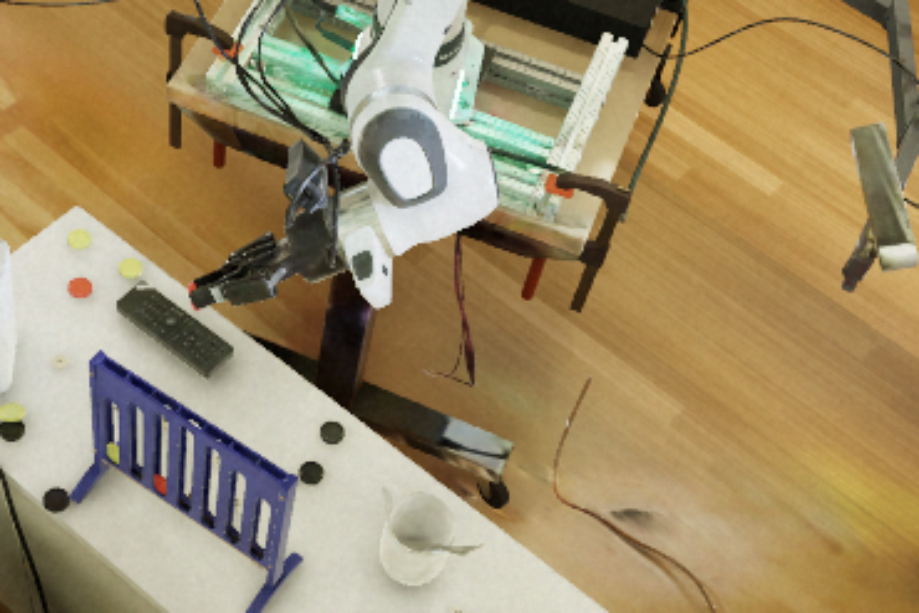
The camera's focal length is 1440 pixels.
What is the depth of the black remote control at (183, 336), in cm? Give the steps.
Actual size ≈ 16.6 cm
Edge pixels: (125, 293), (223, 366)
Size in pixels = sqrt((223 - 125)^2 + (366 - 293)^2) = 122 px
Depth = focal length * actual size / size in pixels = 1440 * 16.6 / 122 = 195.9 cm
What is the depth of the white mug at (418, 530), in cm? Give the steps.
Actual size ≈ 11.0 cm
Edge pixels: (416, 585), (420, 491)
Size in pixels = sqrt((420 - 416)^2 + (585 - 491)^2) = 94 px
Depth = focal length * actual size / size in pixels = 1440 * 11.0 / 94 = 168.5 cm
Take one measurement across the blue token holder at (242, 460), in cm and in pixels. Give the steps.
Actual size ≈ 29.2 cm
Edge pixels: (92, 425), (298, 565)
Size in pixels = sqrt((298 - 92)^2 + (565 - 425)^2) = 249 px
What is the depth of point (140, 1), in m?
3.111
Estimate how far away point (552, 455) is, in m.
2.582
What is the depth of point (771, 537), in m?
2.534
